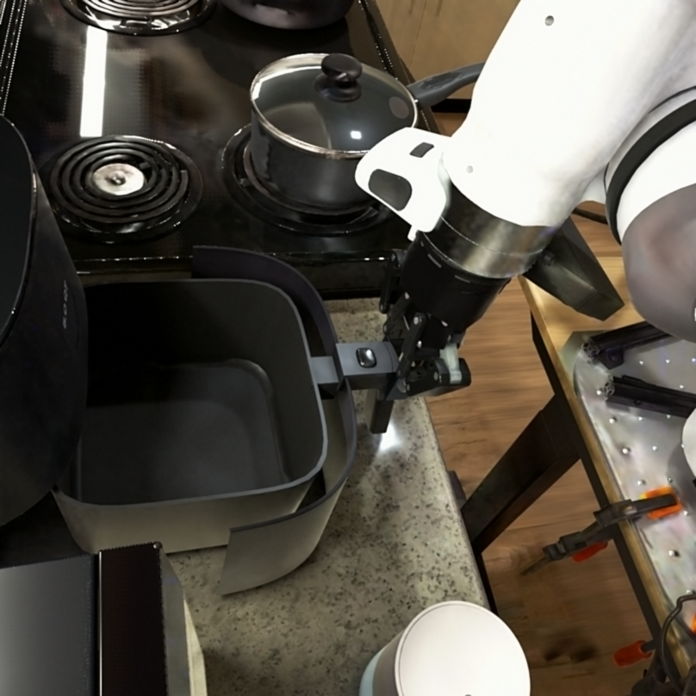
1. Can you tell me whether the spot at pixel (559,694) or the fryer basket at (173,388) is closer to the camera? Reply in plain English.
It's the fryer basket at (173,388).
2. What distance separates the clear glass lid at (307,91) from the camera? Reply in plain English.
That's 66.6 centimeters.
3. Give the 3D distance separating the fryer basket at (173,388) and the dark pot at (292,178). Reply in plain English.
About 26.7 centimeters.
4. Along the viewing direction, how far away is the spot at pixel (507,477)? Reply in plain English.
The depth is 106.8 centimeters.
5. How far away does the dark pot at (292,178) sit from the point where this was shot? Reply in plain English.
I'd say 68.0 centimeters.
